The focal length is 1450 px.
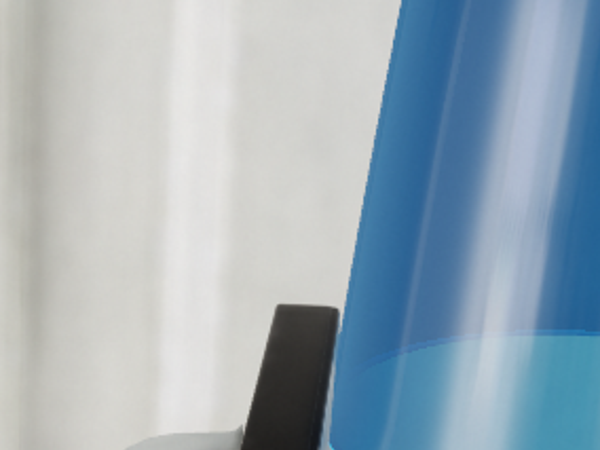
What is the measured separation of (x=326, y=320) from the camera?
0.154m

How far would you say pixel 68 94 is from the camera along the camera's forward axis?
9.48 inches

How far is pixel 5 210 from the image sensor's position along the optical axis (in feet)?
0.797

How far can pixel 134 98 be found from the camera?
24.0cm

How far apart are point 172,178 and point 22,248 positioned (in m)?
0.028

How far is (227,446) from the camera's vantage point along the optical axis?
5.28 inches

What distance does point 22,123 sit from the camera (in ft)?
0.795

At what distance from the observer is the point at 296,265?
238 millimetres

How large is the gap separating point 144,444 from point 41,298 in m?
0.118

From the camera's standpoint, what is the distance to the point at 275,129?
0.233 m

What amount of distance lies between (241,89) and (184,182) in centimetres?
1.9

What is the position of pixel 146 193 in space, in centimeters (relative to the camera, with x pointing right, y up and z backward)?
(-2.5, 0.5, -24.3)

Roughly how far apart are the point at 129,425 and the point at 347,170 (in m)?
0.060

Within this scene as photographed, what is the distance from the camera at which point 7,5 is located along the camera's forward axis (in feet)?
0.772

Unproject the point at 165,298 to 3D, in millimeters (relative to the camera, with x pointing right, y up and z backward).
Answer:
(-22, -12, -246)

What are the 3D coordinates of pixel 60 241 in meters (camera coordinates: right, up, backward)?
(-0.040, -0.003, -0.246)

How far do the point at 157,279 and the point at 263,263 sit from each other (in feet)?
0.064

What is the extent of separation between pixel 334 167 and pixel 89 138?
41mm
